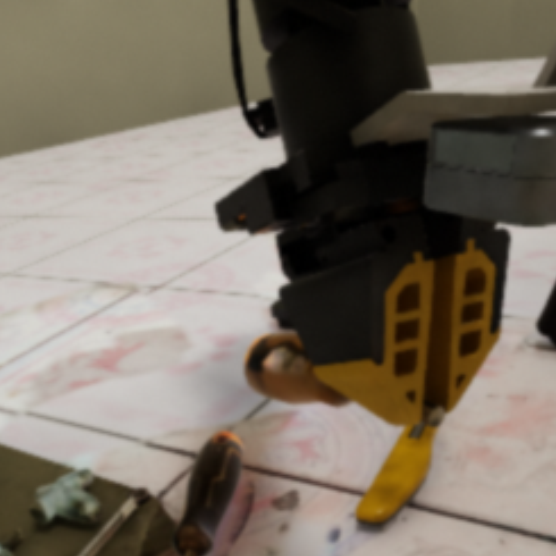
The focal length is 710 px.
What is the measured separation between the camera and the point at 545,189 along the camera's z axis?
0.186m

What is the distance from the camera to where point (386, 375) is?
0.249m

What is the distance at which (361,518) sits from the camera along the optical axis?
40.5cm

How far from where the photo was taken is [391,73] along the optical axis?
257mm

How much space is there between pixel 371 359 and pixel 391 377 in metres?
0.012

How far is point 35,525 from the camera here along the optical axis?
0.434 metres

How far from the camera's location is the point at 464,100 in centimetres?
19.9

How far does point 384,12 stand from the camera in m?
0.260

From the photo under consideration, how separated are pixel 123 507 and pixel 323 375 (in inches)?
9.03

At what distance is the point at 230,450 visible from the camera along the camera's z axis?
44.9 centimetres

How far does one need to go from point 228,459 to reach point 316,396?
0.155 metres

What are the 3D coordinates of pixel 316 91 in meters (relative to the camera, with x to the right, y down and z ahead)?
(0.012, -0.062, 0.259)

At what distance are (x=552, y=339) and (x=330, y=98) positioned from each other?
16.44 inches

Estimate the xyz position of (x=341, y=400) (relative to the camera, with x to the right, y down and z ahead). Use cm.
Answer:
(2.7, 5.3, 30.3)

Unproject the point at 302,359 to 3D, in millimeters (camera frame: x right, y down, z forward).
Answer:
(10, 37, 313)

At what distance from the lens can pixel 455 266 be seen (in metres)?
0.257
